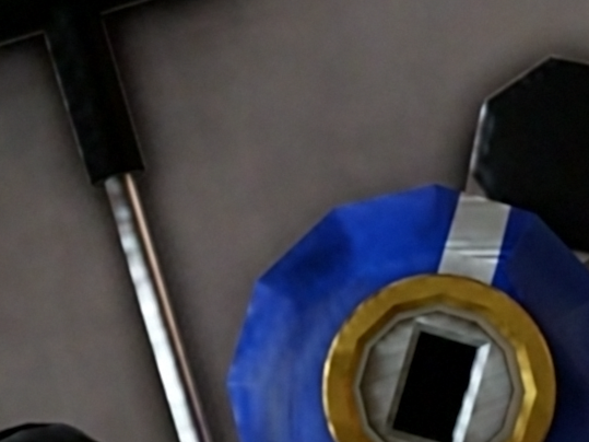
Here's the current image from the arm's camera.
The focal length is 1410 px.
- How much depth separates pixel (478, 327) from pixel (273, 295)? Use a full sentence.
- The depth offset of pixel (273, 295) relative to pixel (478, 327) is 1.4 inches.
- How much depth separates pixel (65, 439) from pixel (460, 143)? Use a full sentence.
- The depth offset of pixel (460, 143) relative to pixel (65, 439) is 4.7 inches.
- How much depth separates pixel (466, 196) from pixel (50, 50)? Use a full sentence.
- The depth offset of pixel (50, 50) relative to pixel (466, 196) is 2.3 inches.
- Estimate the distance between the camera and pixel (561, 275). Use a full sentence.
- Measured from the camera, pixel (561, 275) is 6.3 inches away.
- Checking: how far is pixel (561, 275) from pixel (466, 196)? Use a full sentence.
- The real-world distance between pixel (561, 275) and pixel (466, 196) is approximately 0.6 inches.
